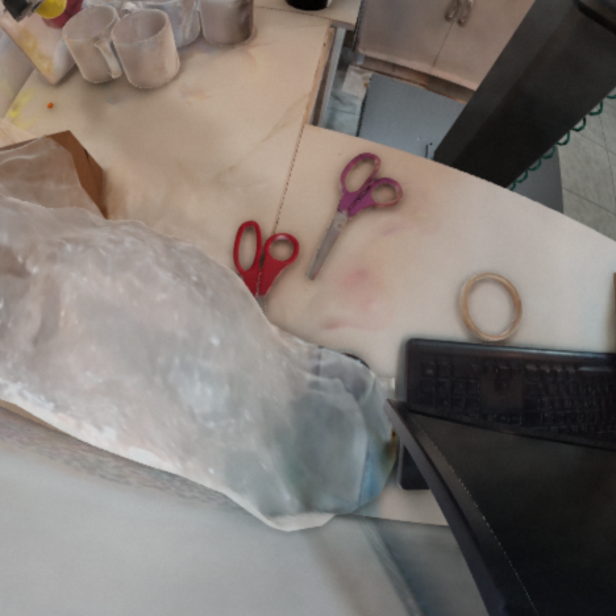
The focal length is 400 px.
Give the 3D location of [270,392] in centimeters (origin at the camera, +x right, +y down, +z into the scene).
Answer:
(-3.4, 7.8, 36.0)

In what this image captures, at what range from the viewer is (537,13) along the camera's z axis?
0.423 m

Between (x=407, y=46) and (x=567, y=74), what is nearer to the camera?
(x=567, y=74)

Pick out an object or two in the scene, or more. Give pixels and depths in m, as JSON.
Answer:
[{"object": "black monitor", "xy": [615, 598], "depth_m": 0.111}, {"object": "cupboard door", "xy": [408, 3], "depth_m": 1.082}, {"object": "pinkish white mug", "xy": [146, 61], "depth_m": 0.425}, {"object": "purple scissors", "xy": [353, 208], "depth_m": 0.460}]

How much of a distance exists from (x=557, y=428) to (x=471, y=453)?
0.856ft

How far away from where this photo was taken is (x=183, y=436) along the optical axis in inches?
11.73

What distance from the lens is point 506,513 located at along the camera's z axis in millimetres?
180

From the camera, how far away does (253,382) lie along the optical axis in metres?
0.348

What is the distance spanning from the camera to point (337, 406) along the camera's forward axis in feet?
1.254

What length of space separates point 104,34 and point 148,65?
0.080 m

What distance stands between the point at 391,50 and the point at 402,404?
1.492 meters

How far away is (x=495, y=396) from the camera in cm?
42.8

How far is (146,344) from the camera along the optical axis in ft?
0.984

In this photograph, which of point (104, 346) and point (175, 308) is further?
point (175, 308)

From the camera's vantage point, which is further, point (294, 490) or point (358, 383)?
point (358, 383)

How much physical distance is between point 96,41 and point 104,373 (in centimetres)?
44.4

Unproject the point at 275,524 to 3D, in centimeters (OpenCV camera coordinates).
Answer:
(-2.5, 18.3, 30.2)

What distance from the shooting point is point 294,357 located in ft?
1.303
